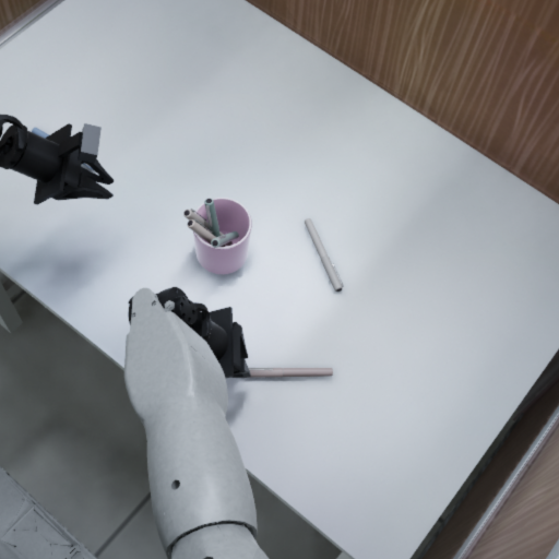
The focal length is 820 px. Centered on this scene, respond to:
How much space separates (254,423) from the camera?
121.4 cm

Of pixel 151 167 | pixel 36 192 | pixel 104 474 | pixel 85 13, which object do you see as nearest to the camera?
pixel 36 192

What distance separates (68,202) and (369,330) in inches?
21.35

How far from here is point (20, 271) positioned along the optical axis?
130.4 centimetres

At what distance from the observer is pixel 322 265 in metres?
1.341

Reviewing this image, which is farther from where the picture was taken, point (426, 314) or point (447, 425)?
point (426, 314)

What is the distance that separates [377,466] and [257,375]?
222 millimetres

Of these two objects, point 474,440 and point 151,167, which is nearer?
point 474,440

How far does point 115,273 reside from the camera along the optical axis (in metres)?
1.312

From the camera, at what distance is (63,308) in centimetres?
127.9

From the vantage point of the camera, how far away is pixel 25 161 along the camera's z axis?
1.081m

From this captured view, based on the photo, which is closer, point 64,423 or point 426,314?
point 426,314

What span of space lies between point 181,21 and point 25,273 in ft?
1.933

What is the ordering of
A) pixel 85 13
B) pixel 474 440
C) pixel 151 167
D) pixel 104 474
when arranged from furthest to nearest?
pixel 104 474, pixel 85 13, pixel 151 167, pixel 474 440

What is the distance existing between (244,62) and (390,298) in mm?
537

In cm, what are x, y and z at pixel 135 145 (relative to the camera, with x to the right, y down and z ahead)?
(-25.0, -23.3, 142.7)

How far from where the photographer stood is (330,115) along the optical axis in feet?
4.860

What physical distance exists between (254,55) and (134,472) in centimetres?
98.8

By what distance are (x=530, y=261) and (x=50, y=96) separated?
2.893ft

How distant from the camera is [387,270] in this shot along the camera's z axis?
134.4 centimetres

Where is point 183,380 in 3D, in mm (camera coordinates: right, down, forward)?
(-106, 112, 908)

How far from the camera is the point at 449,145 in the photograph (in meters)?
1.466

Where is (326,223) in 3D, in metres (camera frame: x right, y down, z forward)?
(0.080, -0.094, 1.378)
